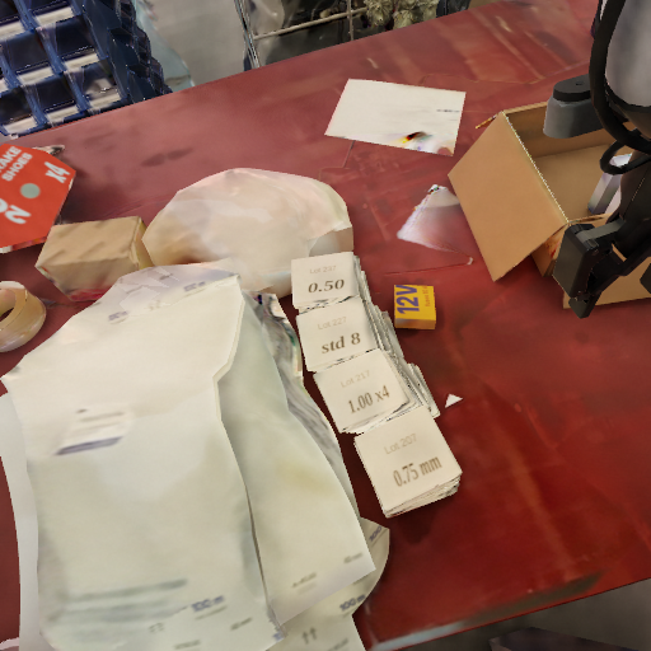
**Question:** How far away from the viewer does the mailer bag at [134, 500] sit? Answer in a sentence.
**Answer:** The range from the camera to the mailer bag at [134, 500] is 401 mm.

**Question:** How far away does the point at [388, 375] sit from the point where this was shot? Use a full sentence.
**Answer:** The camera's distance to the point at [388, 375] comes out to 518 mm.

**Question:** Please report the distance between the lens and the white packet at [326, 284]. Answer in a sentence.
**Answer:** In this image, the depth of the white packet at [326, 284] is roughly 595 mm.

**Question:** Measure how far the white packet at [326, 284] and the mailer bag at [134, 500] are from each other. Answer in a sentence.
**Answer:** The segment joining the white packet at [326, 284] and the mailer bag at [134, 500] has a length of 340 mm.

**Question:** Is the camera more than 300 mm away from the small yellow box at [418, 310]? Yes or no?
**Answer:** Yes

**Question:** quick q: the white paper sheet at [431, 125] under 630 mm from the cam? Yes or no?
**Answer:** No

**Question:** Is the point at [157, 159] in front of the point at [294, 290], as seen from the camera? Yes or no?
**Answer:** No

